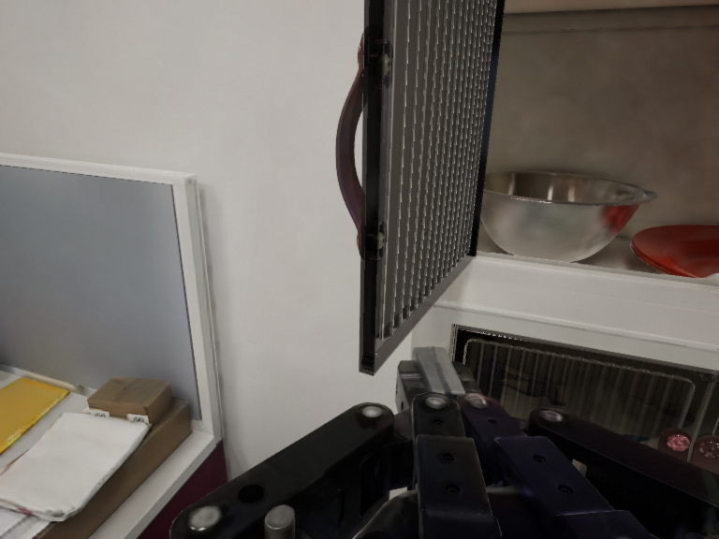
in-plane offset from the tool axis to the silver metal bowl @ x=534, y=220 (inches): right by 6.3, up by 0.9
point x=615, y=309 left-right relation to gripper: right
L/R of point x=609, y=344 w.r.t. gripper: right
the silver metal bowl approach depth from the gripper tips (inches): 10.8
remaining gripper advance to point x=615, y=309 (inches): 6.5
point x=508, y=289 z distance from camera (inches): 14.5
